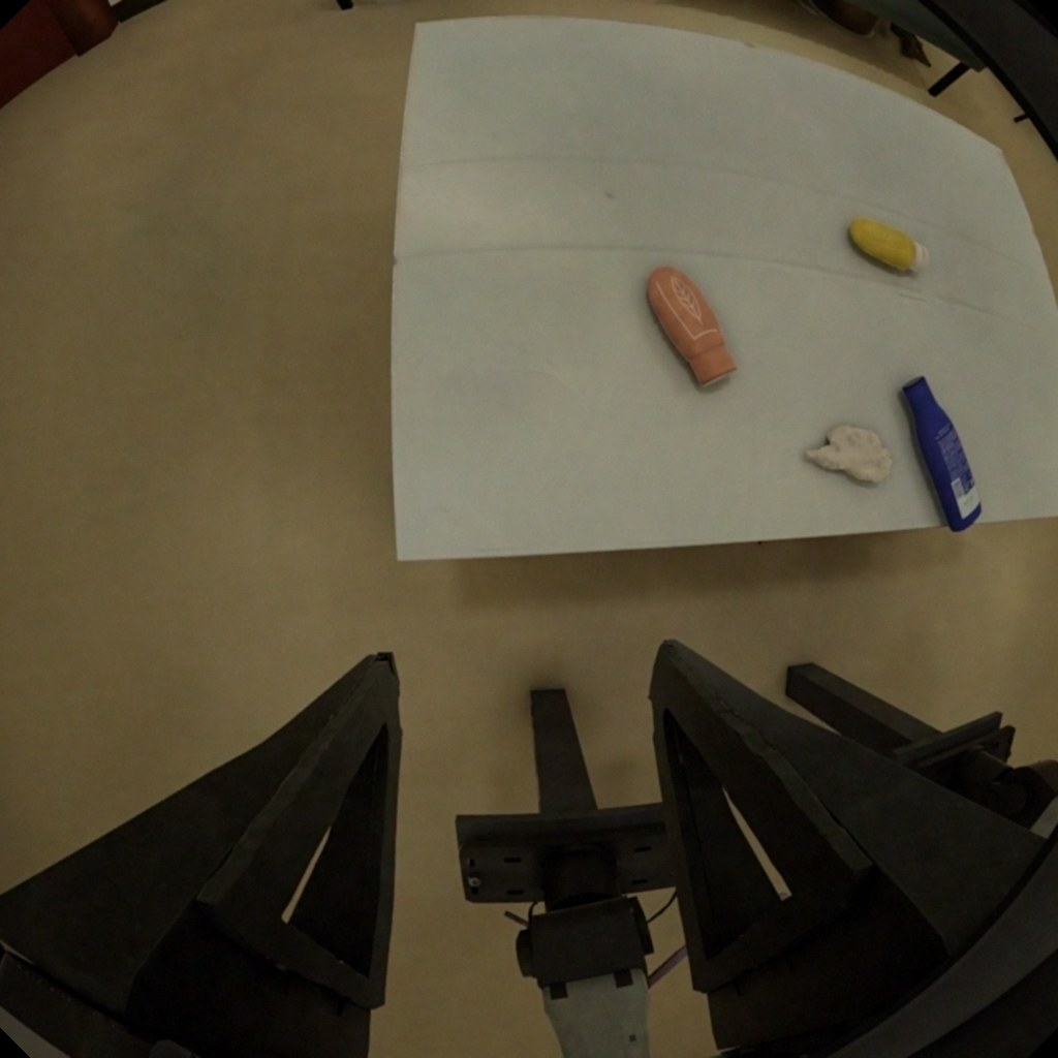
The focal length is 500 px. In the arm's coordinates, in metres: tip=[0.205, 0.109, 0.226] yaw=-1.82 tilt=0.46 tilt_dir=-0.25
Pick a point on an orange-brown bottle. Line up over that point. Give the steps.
Orange-brown bottle: pixel (702, 332)
Spot straight below the gripper: (516, 549)
Error right in the image ≈ 0.147 m
Error up in the image ≈ 0.162 m
Image right, in the arm's axes = (cos(yaw), sin(yaw)) = (cos(-1.82), sin(-1.82)) = (-0.247, -0.969)
Image up, in the arm's axes = (-sin(yaw), cos(yaw)) = (0.969, -0.247)
Move = error right × image right + error up × image up = 0.147 × (-0.247, -0.969) + 0.162 × (0.969, -0.247) = (0.121, -0.182) m
Target = tip + move = (0.205, 0.109) + (0.121, -0.182) = (0.326, -0.073) m
Length of the move = √(0.121² + (-0.182)²) = 0.219 m
Lined up before the move (within 0.02 m)? 0.219 ≥ 0.02, so no
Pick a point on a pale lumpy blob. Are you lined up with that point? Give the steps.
Pale lumpy blob: pixel (861, 449)
Spot straight below the gripper: (516, 549)
Error right in the image ≈ 0.303 m
Error up in the image ≈ 0.075 m
Image right, in the arm's axes = (cos(yaw), sin(yaw)) = (cos(-1.82), sin(-1.82)) = (-0.247, -0.969)
Image up, in the arm's axes = (-sin(yaw), cos(yaw)) = (0.969, -0.247)
Move = error right × image right + error up × image up = 0.303 × (-0.247, -0.969) + 0.075 × (0.969, -0.247) = (-0.002, -0.312) m
Target = tip + move = (0.205, 0.109) + (-0.002, -0.312) = (0.203, -0.203) m
Length of the move = √((-0.002)² + (-0.312)²) = 0.312 m
Lined up (within 0.02 m)? 0.312 ≥ 0.02, so no
